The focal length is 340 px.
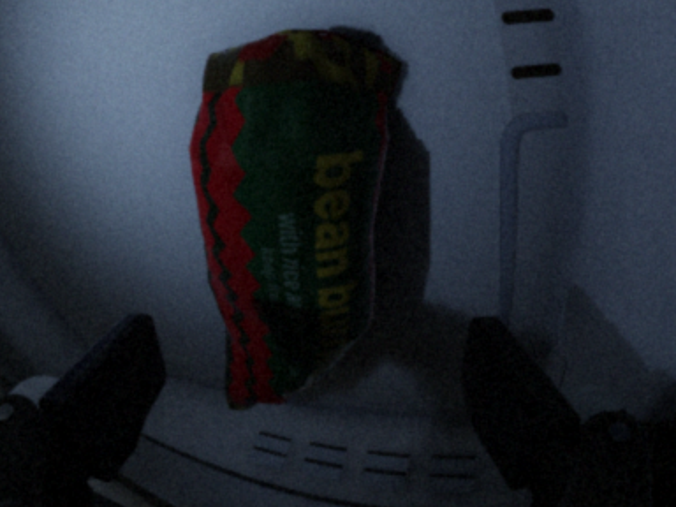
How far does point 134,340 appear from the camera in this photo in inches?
2.58

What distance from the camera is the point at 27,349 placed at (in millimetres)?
289

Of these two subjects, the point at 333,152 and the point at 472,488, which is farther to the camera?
the point at 472,488

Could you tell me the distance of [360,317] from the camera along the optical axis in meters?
0.12

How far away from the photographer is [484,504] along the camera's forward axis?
0.16 metres

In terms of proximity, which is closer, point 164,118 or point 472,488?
point 164,118

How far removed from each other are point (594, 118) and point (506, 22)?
3.6 centimetres

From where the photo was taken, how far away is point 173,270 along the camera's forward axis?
18.1 cm

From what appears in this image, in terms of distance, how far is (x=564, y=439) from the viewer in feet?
0.13

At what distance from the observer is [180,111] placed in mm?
115

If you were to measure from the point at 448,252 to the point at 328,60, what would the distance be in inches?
3.26

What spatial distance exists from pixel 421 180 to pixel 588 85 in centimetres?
6.3

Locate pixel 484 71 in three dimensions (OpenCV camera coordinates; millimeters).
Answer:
(43, -52, 82)

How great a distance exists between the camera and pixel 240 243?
0.282 feet

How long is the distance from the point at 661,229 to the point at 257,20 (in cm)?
12.1

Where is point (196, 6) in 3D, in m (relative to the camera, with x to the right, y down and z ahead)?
(-0.048, -0.082, 0.086)

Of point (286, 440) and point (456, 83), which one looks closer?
point (456, 83)
